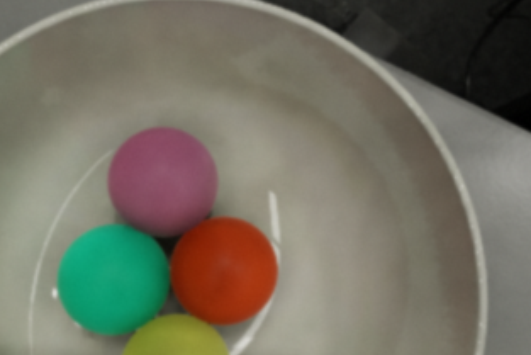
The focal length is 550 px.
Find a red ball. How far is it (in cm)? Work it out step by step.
Pixel: (212, 267)
Edges: (185, 309), (262, 232)
Apparent span = √((262 − 185)² + (309 − 232)²) = 109 px
Physical span ≈ 3.8 cm
Depth = focal length × physical span / apparent span = 550 × 3.8 / 109 = 19.2 cm
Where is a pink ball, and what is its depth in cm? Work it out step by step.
Pixel: (158, 169)
Edges: (106, 182), (218, 182)
Apparent span = 218 − 106 = 112 px
Physical span ≈ 3.8 cm
Depth = focal length × physical span / apparent span = 550 × 3.8 / 112 = 18.7 cm
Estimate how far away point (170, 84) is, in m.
0.198
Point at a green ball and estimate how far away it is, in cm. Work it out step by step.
Pixel: (94, 269)
Edges: (58, 279), (169, 279)
Apparent span = 169 − 58 = 111 px
Physical span ≈ 3.8 cm
Depth = focal length × physical span / apparent span = 550 × 3.8 / 111 = 18.8 cm
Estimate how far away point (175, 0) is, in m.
0.159
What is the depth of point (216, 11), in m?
0.162
